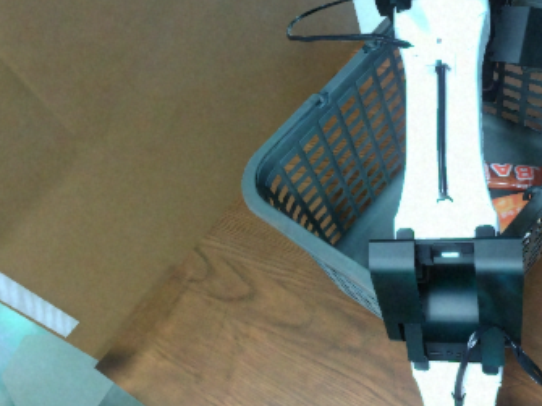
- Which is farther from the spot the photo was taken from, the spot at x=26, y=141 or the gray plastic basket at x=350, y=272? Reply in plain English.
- Of the spot at x=26, y=141 and the gray plastic basket at x=350, y=272, the one farther from the camera is the spot at x=26, y=141.
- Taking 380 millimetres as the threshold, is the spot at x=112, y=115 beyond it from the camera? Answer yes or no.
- yes
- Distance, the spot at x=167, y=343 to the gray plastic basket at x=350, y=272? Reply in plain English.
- The spot at x=167, y=343 and the gray plastic basket at x=350, y=272 are 457 millimetres apart.
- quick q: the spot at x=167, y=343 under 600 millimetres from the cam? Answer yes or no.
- no
